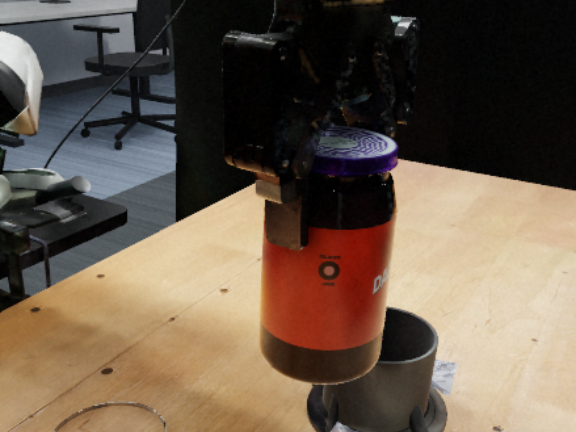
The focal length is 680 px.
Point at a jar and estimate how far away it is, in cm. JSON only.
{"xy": [331, 336], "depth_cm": 35.9}
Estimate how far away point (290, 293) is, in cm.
35.5
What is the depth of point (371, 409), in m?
0.472
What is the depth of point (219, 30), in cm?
121.6
